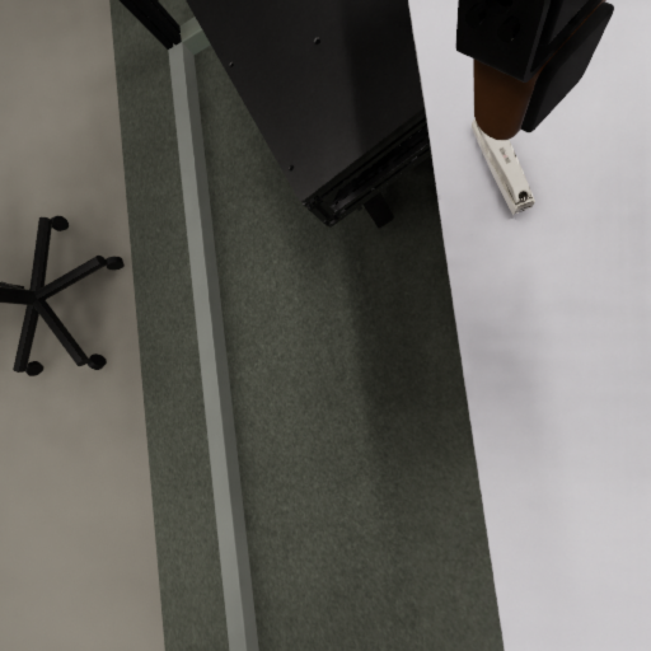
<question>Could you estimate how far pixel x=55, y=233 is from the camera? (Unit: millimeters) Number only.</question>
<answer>1383</answer>
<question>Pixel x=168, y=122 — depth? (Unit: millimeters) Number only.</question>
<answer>1183</answer>
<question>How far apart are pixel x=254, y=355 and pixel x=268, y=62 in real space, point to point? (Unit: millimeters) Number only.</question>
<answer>711</answer>
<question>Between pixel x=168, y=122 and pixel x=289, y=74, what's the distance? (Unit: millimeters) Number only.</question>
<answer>857</answer>
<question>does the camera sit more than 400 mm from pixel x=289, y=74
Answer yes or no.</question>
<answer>yes</answer>
